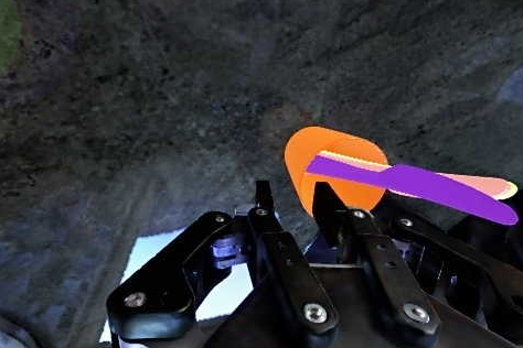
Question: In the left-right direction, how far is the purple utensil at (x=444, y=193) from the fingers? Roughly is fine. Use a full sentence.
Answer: The left-right offset of the purple utensil at (x=444, y=193) with respect to the end effector is 11 centimetres to the right.

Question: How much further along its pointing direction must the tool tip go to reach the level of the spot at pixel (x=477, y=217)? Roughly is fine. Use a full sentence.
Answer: Along the gripper's pointing direction, the spot at pixel (x=477, y=217) lies ahead of the fingertips by 16 centimetres.

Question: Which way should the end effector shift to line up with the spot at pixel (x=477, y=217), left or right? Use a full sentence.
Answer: Relative to the gripper, the spot at pixel (x=477, y=217) is on the right.

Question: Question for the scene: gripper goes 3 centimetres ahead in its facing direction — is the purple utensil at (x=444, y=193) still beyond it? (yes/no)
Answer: No.

